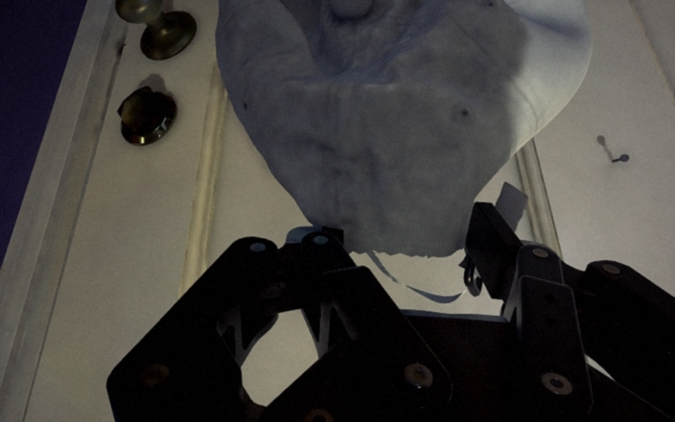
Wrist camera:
(1) Find the depth of the surface at (197, 84). Measure in inches. Reply in plain English.
Solution: Approximately 16.2 inches.
(2) what is distance of the surface at (612, 329) to the camera
Measure in inches. Reply in plain English.
Solution: I'd say 4.9 inches.
(3) Camera distance of the surface at (437, 384)? Measure in inches. Reply in plain English.
Solution: 2.8 inches from the camera.
